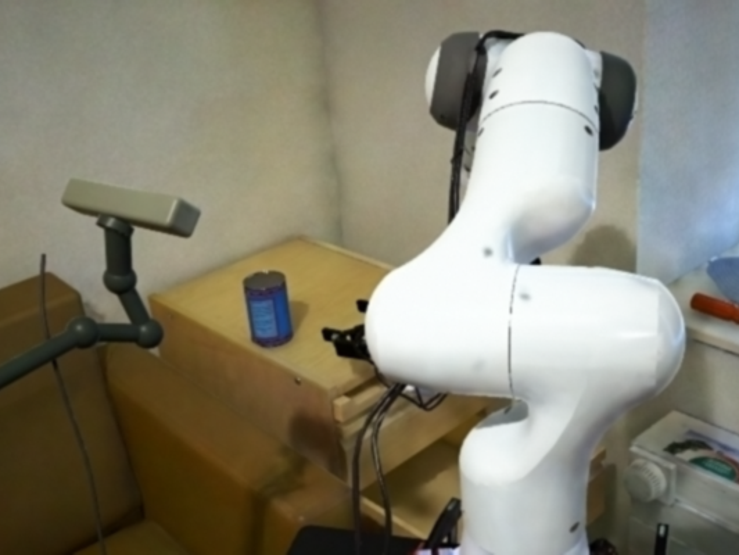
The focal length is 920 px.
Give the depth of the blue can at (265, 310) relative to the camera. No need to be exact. 1.6 m
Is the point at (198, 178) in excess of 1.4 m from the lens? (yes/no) yes
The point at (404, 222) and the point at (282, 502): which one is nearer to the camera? the point at (282, 502)
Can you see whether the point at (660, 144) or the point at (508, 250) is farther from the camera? the point at (660, 144)
